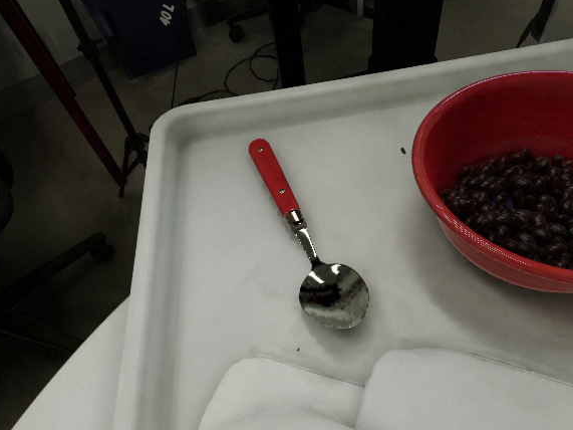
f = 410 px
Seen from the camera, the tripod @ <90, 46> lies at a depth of 99.7 cm.
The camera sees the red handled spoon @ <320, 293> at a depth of 24.7 cm.
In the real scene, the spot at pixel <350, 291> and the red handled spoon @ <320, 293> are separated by 1.9 cm, point to point.
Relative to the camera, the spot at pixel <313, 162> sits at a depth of 32.9 cm.
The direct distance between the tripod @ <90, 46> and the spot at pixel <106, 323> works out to 91.4 cm.
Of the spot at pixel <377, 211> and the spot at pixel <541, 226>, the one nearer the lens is the spot at pixel <541, 226>.
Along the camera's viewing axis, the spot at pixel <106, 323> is 26.4 cm out.
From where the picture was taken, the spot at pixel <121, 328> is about 26.0 cm away.
